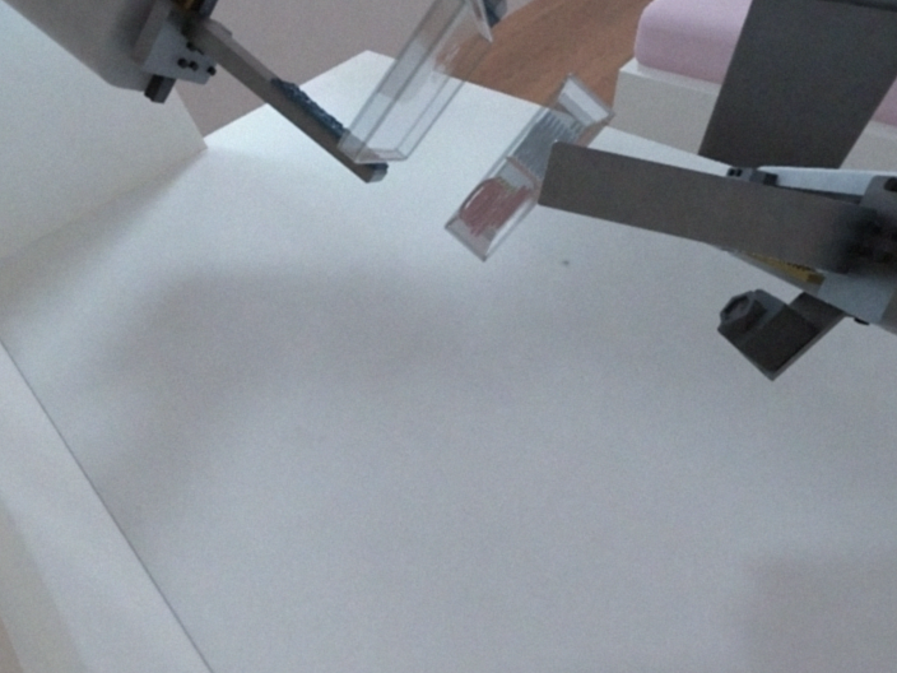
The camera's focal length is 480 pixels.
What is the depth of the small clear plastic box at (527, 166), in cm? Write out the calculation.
Real size ≈ 6.2 cm
Edge pixels: (461, 243), (593, 92)
Size in pixels = sqrt((593 - 461)^2 + (243 - 92)^2) = 201 px
Distance = focal length * real size / size in pixels = 480 * 6.2 / 201 = 14.8 cm
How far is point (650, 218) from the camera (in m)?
0.142
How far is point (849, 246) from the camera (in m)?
0.135
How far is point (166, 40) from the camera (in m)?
0.180
